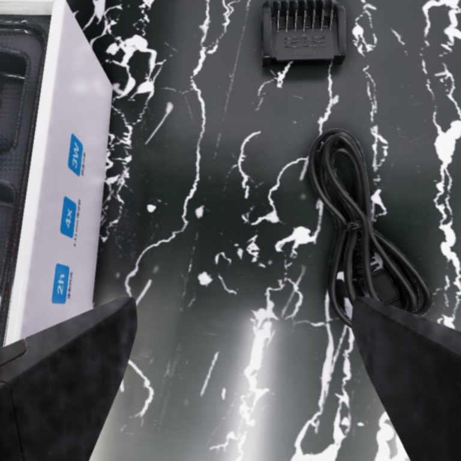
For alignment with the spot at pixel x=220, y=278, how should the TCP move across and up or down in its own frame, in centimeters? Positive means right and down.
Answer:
(-0.9, 2.1)
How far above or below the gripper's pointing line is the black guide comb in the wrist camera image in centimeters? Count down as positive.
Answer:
-11.1
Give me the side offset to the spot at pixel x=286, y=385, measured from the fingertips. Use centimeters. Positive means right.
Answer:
2.4
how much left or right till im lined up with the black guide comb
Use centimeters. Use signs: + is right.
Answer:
5.2
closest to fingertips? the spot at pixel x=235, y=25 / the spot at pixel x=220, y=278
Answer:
spot at pixel x=220, y=278
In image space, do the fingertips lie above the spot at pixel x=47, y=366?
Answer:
Yep
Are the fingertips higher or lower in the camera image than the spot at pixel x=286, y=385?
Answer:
Higher
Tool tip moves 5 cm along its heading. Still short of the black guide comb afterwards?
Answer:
Yep
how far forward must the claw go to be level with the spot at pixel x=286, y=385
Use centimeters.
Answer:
5.6
